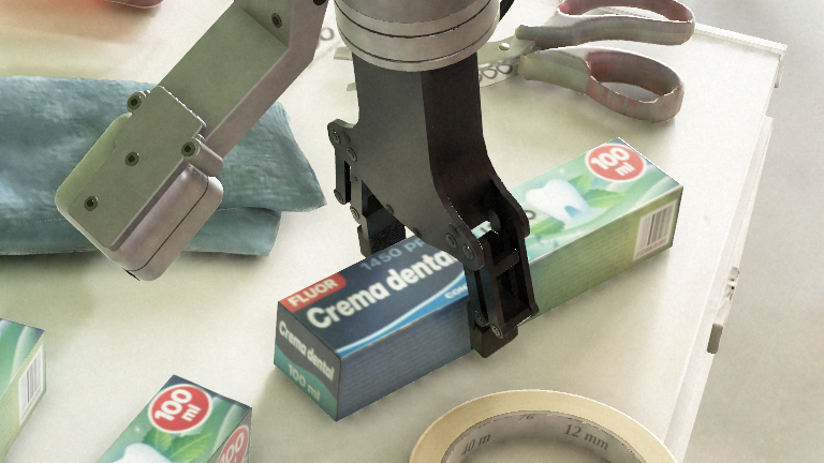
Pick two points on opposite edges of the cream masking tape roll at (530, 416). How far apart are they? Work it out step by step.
Actual size ≈ 8.2 cm
Edges: (429, 426), (644, 426)
Size in pixels = 644 − 429 = 215 px
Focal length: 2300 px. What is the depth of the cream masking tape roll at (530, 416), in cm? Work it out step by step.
Depth = focal length × actual size ÷ size in pixels = 2300 × 8.2 ÷ 215 = 87.7 cm
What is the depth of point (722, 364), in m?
2.274
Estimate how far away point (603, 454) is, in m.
0.871
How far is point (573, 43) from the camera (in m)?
1.054
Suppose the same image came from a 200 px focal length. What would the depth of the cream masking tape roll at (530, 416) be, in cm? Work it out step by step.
Depth = focal length × actual size ÷ size in pixels = 200 × 8.2 ÷ 215 = 7.6 cm
